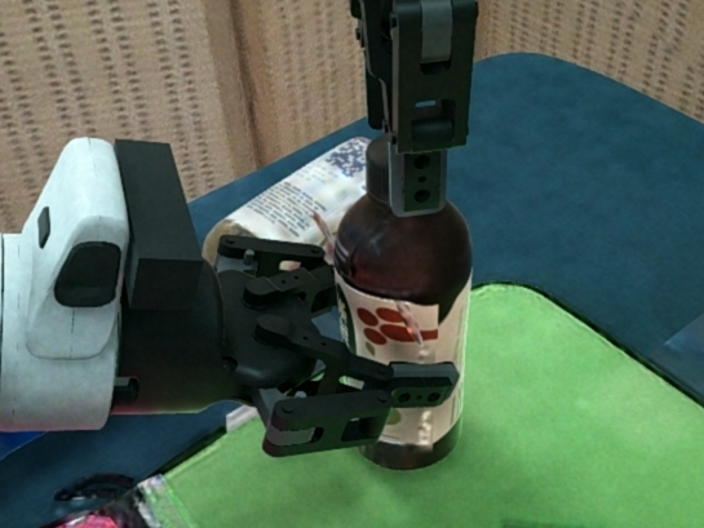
Q: Depth reading at the spot at (598,509) in millimeters?
A: 470 millimetres
Q: Find the distance between the spot at (97,497) and the spot at (561,524). Measure in millimeters.
A: 253 millimetres
Q: Depth reading at the spot at (652,23) in millimeters?
A: 1176 millimetres
Q: Let me check the distance from the spot at (222,524) to the spot at (88,74). Measure in millimeters.
A: 684 millimetres
Q: Which one is closer to the lens, the spot at (222,524) or the spot at (88,74), in this image?
A: the spot at (222,524)
Q: Measure the straight-line distance from the spot at (598,509) to the spot at (652,23). Measure in millimeters.
A: 873 millimetres
Q: Let me know the depth of the spot at (301,247). Measure in millimeters.
A: 484 millimetres
